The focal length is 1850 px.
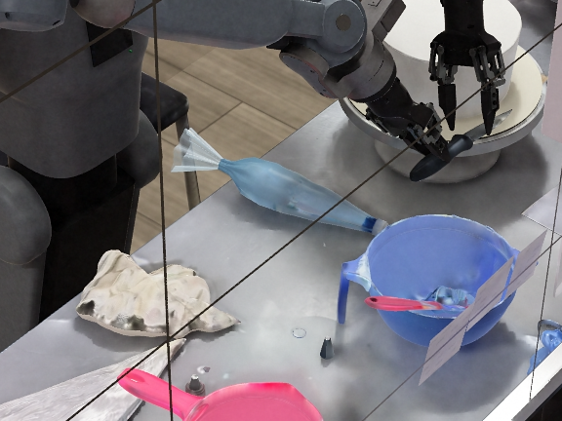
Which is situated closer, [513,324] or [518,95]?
[513,324]

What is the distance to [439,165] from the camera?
2307 millimetres

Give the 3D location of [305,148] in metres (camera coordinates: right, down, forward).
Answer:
(0.036, -0.089, 2.667)

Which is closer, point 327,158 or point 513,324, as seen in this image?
point 513,324

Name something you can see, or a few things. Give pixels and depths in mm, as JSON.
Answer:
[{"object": "pink spatula", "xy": [448, 300], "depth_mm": 2343}, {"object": "crumpled white cloth", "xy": [120, 312], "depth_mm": 2354}, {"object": "light blue piping bag", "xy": [260, 183], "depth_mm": 2523}, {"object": "black handled knife", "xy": [464, 140], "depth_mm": 2340}]

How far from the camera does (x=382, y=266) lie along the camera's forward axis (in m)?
2.402

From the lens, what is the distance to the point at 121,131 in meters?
2.495

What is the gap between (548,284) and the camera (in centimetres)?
245.3

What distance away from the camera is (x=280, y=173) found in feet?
8.290

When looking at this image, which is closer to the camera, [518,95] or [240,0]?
[240,0]

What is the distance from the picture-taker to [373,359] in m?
2.343

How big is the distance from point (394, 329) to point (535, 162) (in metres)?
0.446

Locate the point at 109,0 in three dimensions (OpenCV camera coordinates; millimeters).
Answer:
(-181, -223, 1956)

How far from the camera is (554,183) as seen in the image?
102.85 inches

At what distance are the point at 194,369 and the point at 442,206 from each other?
0.464 meters

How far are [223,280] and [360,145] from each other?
34.6 centimetres

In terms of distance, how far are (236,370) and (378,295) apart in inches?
7.98

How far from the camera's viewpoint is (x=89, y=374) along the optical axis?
2.298 m
